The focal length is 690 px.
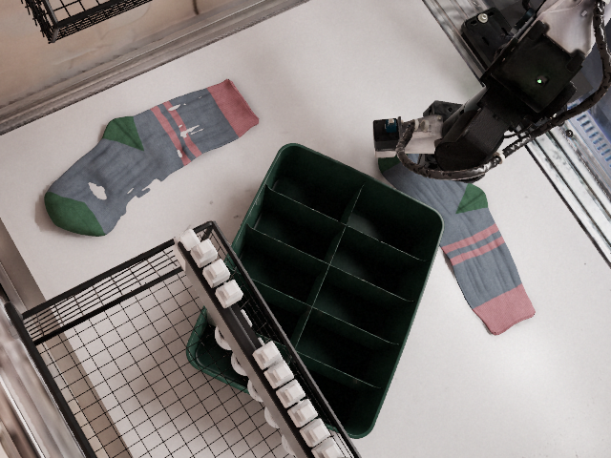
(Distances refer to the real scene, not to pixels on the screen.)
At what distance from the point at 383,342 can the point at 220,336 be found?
36.7 cm

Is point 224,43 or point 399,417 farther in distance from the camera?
point 224,43

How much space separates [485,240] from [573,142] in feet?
0.755

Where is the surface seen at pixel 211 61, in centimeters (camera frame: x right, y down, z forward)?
(-13.3, -23.7, 97.9)

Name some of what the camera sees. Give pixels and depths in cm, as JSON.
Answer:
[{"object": "blue sock", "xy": [134, 147], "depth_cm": 91.6}, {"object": "black wire basket", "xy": [16, 327], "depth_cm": 39.0}]

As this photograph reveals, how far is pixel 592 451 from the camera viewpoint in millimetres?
933

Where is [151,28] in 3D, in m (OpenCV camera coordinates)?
(-0.224, -0.292, 1.006)

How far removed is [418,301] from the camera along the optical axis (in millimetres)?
850

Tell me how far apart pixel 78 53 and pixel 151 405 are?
1.605ft

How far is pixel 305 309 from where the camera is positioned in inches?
33.72

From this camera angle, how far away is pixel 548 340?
38.04 inches

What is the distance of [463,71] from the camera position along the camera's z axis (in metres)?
1.064

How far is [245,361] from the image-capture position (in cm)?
47.5

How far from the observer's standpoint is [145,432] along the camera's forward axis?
821 mm

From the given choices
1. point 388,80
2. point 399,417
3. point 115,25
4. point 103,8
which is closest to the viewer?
point 103,8

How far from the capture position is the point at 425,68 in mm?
1051

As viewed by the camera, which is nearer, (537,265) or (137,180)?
(137,180)

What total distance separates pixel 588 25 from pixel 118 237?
0.593 meters
